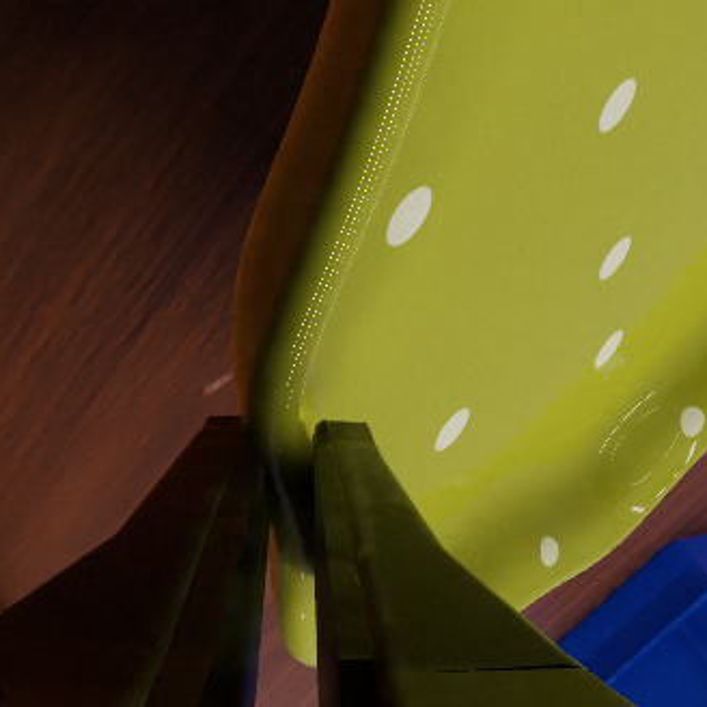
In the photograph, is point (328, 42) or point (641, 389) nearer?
point (328, 42)

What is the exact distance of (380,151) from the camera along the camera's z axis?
110 mm

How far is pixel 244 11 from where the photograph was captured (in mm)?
182

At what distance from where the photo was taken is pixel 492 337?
18.6 cm

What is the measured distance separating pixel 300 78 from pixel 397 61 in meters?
0.094

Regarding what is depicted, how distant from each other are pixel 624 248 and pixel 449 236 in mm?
53

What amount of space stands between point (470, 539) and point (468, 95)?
0.302 ft

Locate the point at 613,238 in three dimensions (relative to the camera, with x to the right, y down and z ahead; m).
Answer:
(0.035, -0.015, 0.199)

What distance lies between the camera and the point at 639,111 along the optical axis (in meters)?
0.180

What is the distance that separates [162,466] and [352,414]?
10.0 centimetres

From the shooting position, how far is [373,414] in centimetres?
17.1

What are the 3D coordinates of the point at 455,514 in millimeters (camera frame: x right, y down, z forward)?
(15, 24, 215)

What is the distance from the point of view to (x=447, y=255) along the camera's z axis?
16.2 cm

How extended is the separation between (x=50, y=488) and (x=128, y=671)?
167mm

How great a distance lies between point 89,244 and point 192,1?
0.128 ft

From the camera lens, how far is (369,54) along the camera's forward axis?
4.20 inches

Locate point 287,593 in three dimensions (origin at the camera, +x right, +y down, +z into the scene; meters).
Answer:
(-0.007, 0.025, 0.150)

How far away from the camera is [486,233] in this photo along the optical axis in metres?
0.166

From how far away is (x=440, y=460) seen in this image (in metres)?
0.198
